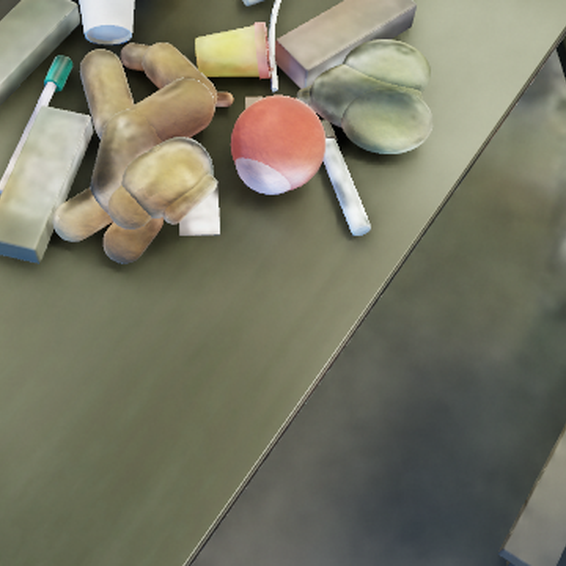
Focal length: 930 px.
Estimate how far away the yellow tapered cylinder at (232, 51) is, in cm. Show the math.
Physical size ≈ 6.1 cm
Opposite edges: (196, 55), (268, 49)
Apparent size = sqrt((268 - 196)^2 + (55 - 49)^2) = 72 px
Distance from the camera = focal length * physical size / apparent size = 930 * 6.1 / 72 = 78.8 cm
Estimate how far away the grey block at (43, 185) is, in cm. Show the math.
Physical size ≈ 4.6 cm
Opposite edges: (11, 172), (67, 195)
Apparent size = sqrt((67 - 11)^2 + (195 - 172)^2) = 61 px
Distance from the camera = focal length * physical size / apparent size = 930 * 4.6 / 61 = 70.1 cm
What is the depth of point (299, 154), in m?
0.69
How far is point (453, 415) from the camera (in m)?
1.43
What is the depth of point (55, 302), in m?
0.69
